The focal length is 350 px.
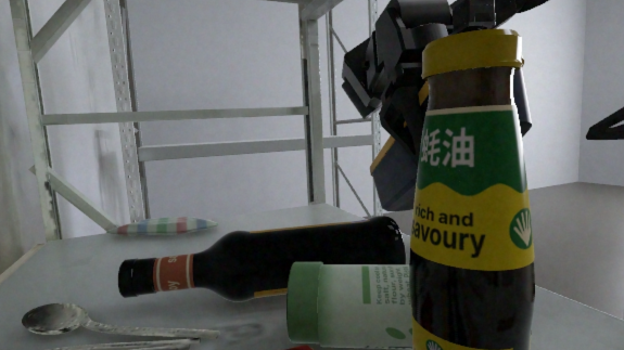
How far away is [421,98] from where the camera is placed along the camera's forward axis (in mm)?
333

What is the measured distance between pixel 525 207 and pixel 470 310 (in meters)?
0.045

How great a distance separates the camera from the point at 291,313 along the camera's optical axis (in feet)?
0.735

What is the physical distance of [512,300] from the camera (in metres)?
0.130

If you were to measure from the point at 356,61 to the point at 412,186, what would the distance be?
30.0cm

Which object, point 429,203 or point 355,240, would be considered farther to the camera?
point 355,240

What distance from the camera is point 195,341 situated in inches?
9.78

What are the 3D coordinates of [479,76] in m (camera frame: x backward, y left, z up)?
(-0.129, -0.062, 0.037)

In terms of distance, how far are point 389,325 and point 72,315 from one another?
0.853ft

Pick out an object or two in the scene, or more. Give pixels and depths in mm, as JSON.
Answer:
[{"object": "dark soy sauce bottle", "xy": [219, 264], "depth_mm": 288}, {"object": "brown sauce bottle", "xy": [469, 244], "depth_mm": 131}]

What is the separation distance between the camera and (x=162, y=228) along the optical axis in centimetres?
53.2

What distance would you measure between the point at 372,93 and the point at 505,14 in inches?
11.52

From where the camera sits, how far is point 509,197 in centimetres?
12.9

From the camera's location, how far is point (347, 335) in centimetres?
22.1

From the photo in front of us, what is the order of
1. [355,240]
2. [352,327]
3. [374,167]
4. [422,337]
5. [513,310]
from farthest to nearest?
[374,167]
[355,240]
[352,327]
[422,337]
[513,310]

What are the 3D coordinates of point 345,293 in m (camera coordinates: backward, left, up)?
(-0.225, -0.022, -0.077)

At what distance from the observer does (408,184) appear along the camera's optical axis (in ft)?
1.307

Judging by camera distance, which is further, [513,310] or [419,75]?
[419,75]
